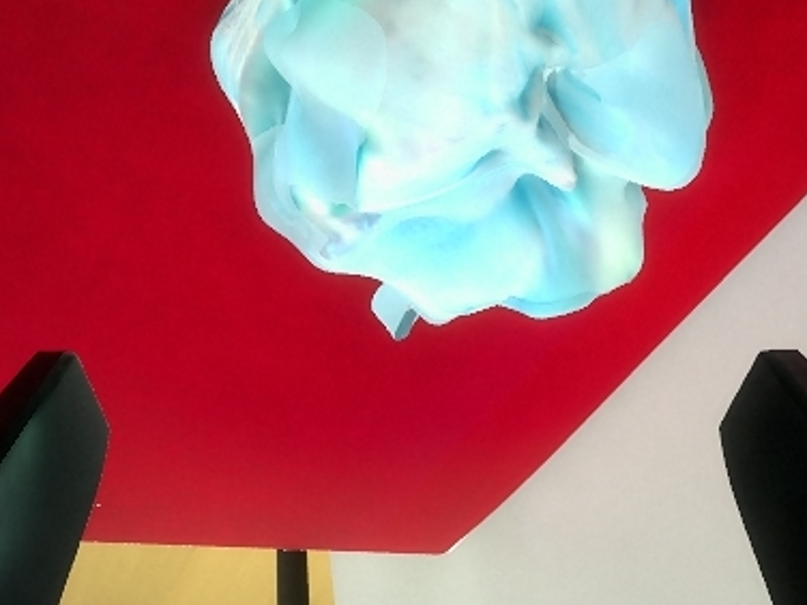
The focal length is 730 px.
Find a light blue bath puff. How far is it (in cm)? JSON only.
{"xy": [535, 116], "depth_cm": 17.1}
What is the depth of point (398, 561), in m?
0.68
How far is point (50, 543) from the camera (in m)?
0.10
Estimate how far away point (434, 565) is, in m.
0.63
